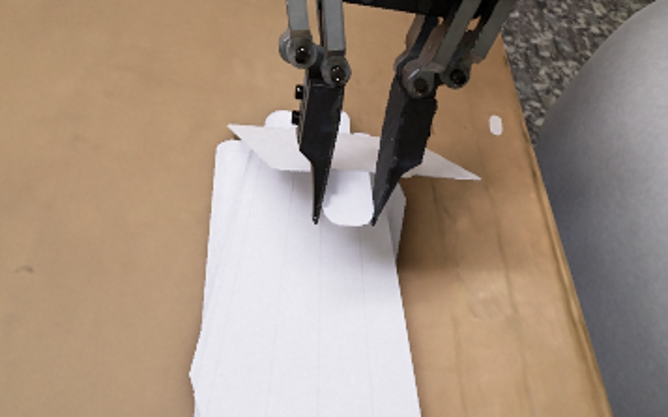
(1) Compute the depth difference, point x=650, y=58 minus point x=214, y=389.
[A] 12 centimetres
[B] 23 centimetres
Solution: A
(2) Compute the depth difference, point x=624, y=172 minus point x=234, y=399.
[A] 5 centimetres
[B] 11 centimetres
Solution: B
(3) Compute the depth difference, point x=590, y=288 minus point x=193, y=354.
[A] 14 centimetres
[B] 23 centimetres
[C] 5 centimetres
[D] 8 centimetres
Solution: A
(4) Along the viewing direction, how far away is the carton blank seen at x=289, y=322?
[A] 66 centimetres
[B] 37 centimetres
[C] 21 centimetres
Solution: B
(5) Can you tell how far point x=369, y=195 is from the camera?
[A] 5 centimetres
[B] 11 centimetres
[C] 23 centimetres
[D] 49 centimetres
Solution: C
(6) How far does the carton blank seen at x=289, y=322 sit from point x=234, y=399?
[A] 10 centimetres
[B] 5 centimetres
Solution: B
